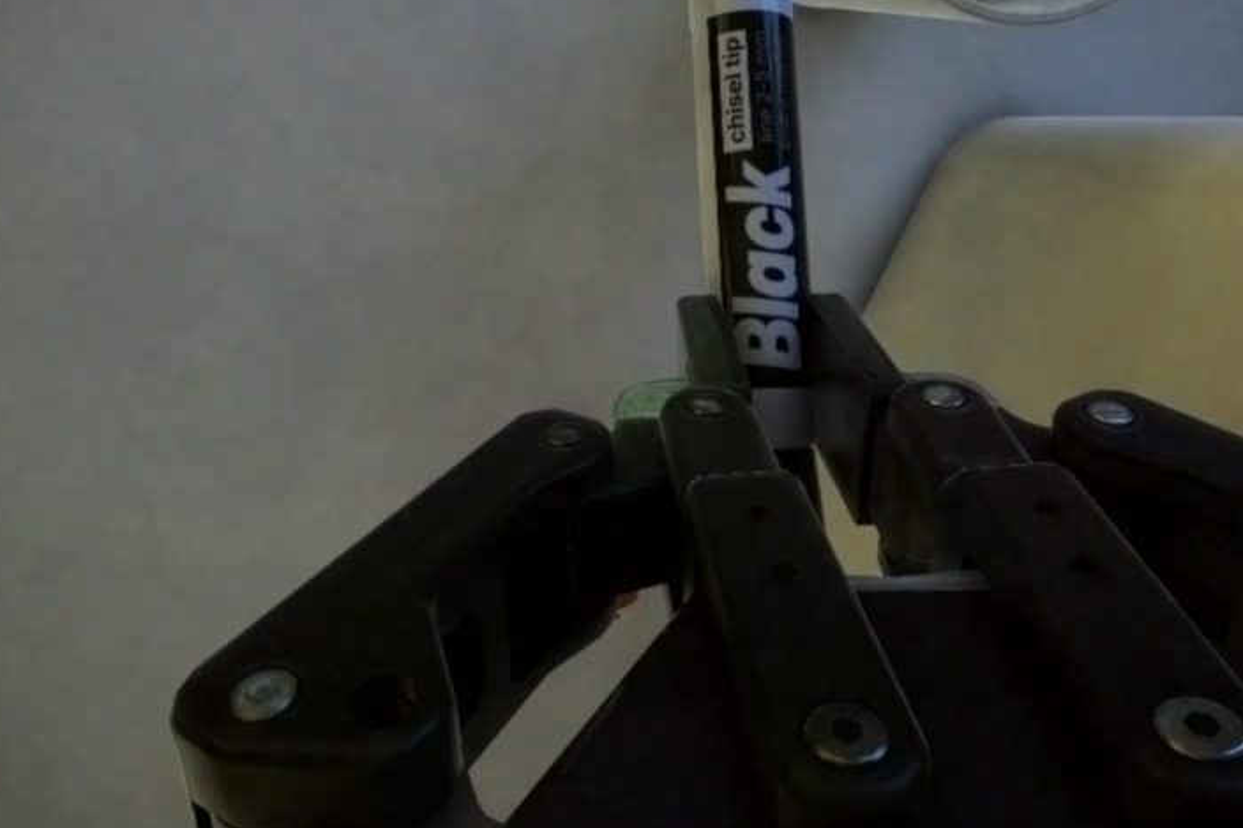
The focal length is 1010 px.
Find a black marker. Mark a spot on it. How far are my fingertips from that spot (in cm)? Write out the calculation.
Where the fingertips would meet: pixel (757, 345), depth ~ 17.2 cm
Black marker: pixel (760, 131), depth ~ 16.5 cm
Ahead = object depth - fingertip depth = 16.5 - 17.2 = -0.7 cm
Right of the fingertips ~ -0.1 cm
Down from the fingertips ~ -3.5 cm
Total distance = sqrt(ahead**2 + right**2 + down**2) = sqrt((-0.7)**2 + (-0.1)**2 + (-3.5)**2) = 3.6 cm
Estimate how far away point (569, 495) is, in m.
0.11
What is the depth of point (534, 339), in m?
0.31
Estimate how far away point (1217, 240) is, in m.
0.21
